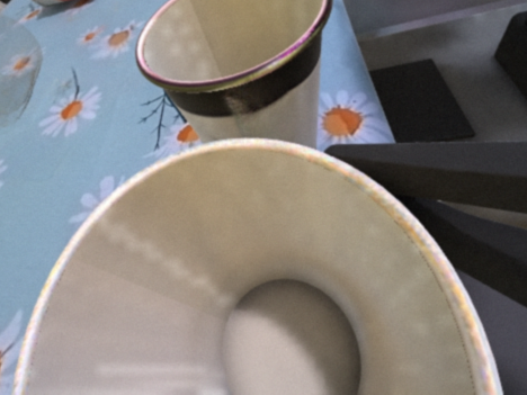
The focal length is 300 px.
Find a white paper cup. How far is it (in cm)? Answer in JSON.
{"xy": [238, 19], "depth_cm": 14.8}
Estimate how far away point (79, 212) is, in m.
0.204
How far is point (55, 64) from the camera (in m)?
0.345
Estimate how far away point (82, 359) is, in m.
0.067
